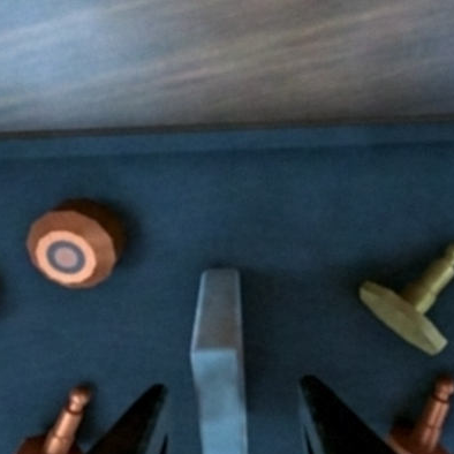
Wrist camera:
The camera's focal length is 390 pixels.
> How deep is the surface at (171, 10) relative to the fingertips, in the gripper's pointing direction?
About 2.6 cm
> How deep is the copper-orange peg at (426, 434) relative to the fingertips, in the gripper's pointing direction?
About 1.3 cm
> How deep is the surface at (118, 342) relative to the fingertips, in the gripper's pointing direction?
About 2.5 cm
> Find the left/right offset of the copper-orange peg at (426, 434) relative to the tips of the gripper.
6.2 cm right
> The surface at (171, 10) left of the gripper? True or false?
True
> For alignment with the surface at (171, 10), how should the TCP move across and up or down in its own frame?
1.2 cm left / 8.7 cm up
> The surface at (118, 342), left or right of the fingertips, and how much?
3.5 cm left
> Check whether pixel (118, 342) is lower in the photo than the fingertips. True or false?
False
